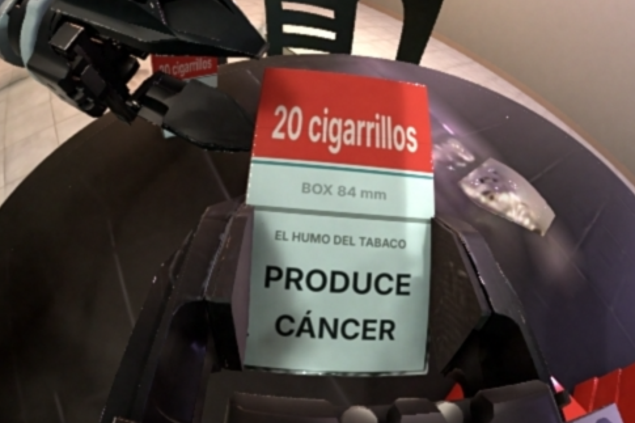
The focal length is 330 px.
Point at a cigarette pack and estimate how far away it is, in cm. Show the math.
Pixel: (346, 159)
Opposite edges: (254, 220), (430, 225)
Span in pixels = sqrt((430 - 254)**2 + (225 - 220)**2) = 176 px
Physical span ~ 5.0 cm
Depth = focal length * physical span / span in pixels = 330 * 5.0 / 176 = 9.4 cm
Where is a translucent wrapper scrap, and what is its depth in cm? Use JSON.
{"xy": [499, 183], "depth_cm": 30.1}
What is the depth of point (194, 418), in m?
0.05
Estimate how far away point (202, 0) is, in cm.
8.0
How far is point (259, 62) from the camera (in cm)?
41.2
